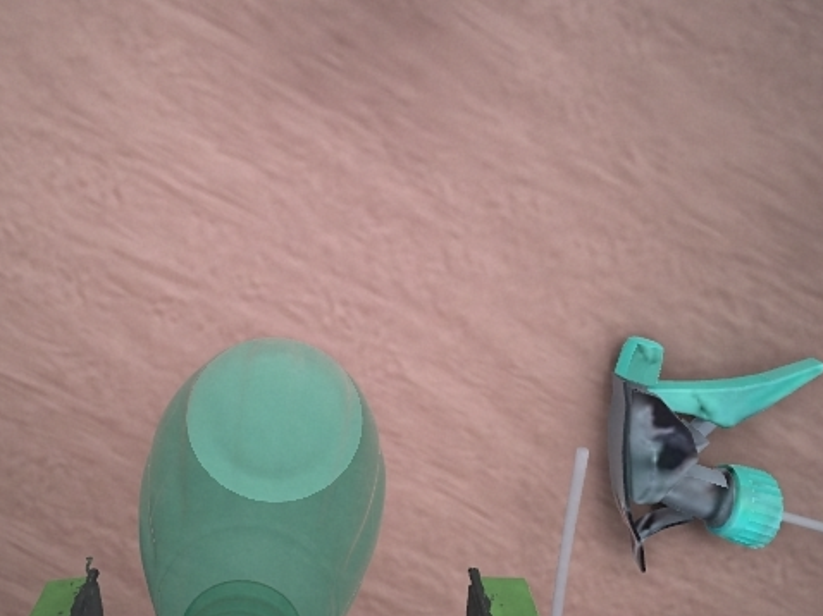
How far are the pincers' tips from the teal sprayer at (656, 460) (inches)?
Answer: around 8 inches
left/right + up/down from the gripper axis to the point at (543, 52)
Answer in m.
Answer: right: 0.09 metres, up: 0.09 metres
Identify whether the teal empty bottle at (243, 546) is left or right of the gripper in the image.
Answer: left
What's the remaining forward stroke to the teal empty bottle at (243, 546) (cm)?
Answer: around 4 centimetres
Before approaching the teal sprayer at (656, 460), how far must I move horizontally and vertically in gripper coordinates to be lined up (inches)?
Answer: right: 5 inches, down: 2 inches
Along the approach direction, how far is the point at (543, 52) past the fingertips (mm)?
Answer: around 171 millimetres
